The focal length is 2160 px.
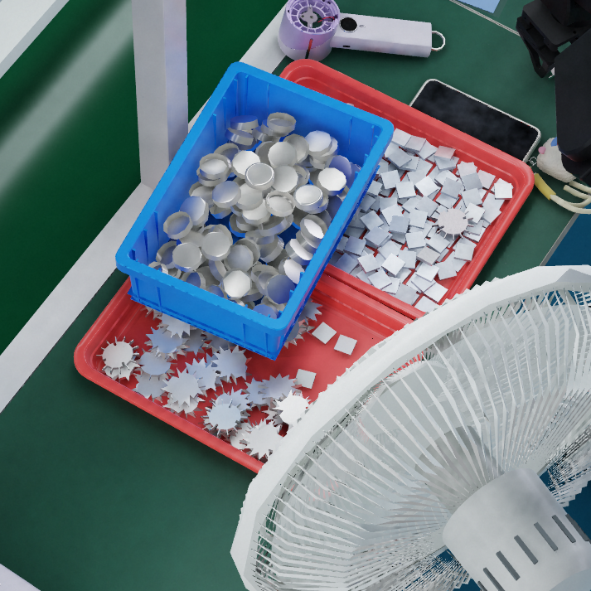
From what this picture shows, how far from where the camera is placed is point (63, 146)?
246.7 cm

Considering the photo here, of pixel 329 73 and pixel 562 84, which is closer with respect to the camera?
pixel 562 84

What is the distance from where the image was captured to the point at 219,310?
7.314ft

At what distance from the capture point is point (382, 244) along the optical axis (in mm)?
2394

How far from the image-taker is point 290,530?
1.846m

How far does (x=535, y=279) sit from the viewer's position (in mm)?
1839

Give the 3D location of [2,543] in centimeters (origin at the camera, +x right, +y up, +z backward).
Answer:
(-30.0, -25.4, -221.3)

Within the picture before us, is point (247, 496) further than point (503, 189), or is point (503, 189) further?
point (503, 189)

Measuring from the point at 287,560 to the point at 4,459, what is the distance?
1.621ft

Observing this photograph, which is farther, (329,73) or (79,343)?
(329,73)

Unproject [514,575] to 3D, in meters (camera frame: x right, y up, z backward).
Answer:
(0.189, -0.241, -1.859)

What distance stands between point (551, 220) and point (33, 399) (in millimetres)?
615

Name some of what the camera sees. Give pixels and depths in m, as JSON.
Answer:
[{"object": "white plush charm", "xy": [549, 160], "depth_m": 2.441}, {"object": "metal cap", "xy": [313, 200], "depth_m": 2.314}, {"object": "handheld fan", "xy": [318, 34], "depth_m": 2.484}, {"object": "spiked disc", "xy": [123, 351], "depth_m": 2.313}]

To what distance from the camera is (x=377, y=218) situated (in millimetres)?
2414

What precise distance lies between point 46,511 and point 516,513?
573 mm

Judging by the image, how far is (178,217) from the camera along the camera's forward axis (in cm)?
232.0

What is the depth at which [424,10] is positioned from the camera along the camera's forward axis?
2.581 metres

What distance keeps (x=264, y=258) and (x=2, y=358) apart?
0.303 metres
